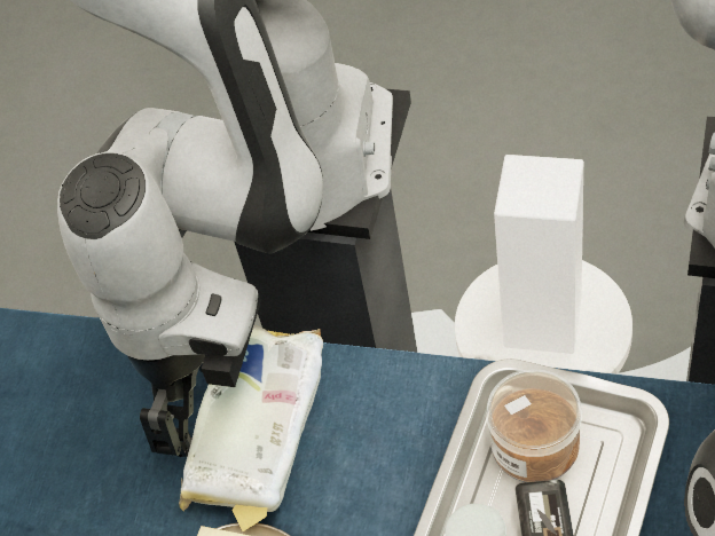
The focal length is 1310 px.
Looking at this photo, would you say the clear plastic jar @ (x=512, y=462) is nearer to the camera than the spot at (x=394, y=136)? yep
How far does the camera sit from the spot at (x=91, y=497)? 4.1 ft
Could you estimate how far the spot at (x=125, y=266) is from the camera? 3.3 ft
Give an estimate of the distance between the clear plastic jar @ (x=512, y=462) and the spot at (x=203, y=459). 0.9 ft
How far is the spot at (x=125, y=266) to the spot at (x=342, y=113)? 1.3 ft
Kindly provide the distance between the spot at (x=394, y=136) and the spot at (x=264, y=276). 0.7 ft
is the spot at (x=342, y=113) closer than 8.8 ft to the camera yep
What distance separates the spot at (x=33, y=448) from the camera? 4.2 ft
